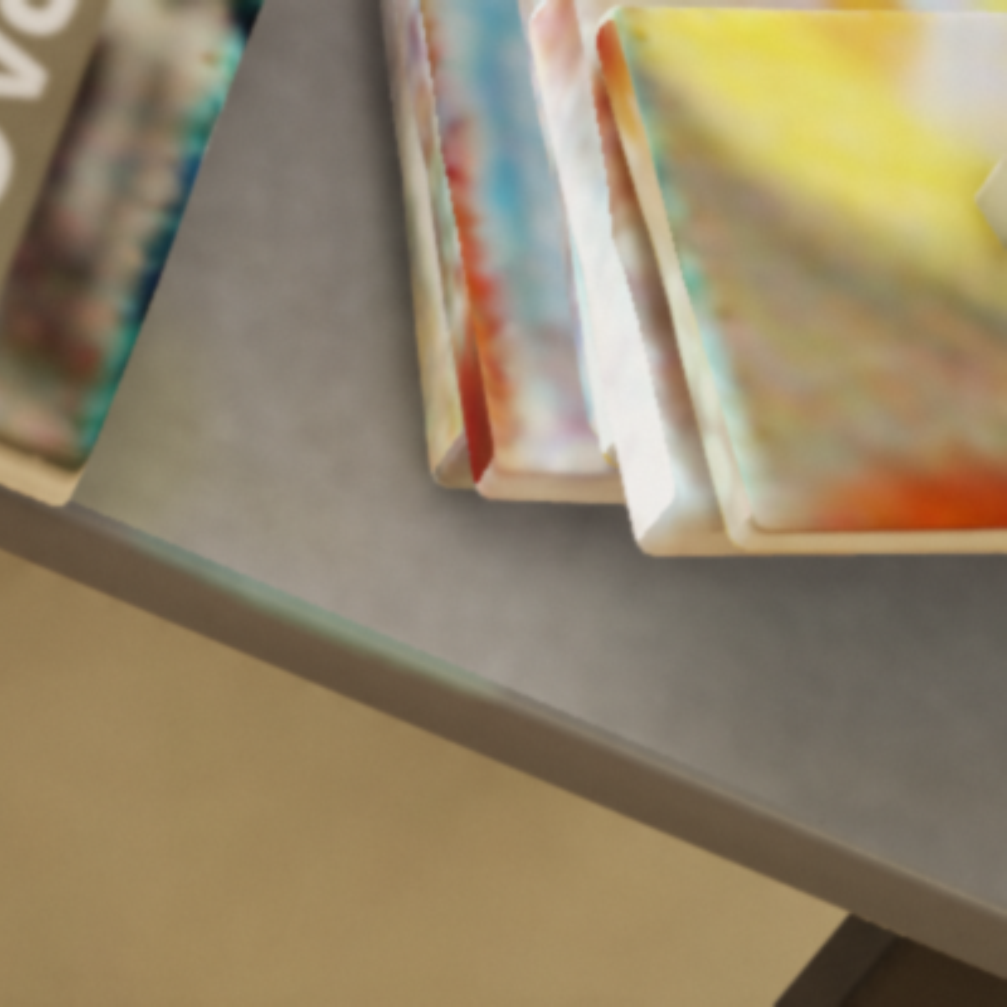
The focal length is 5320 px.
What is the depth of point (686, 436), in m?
1.100
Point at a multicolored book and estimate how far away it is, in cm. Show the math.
Location: (529, 421)
Edges: (438, 267), (558, 241)
Size in the image = √((558 - 438)² + (267 - 241)²) = 123 px
Physical size ≈ 2.7 cm
Depth = focal length × physical size / size in the image = 5320 × 2.7 / 123 = 116.8 cm
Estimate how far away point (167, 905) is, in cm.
199.2
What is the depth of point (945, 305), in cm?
111.5
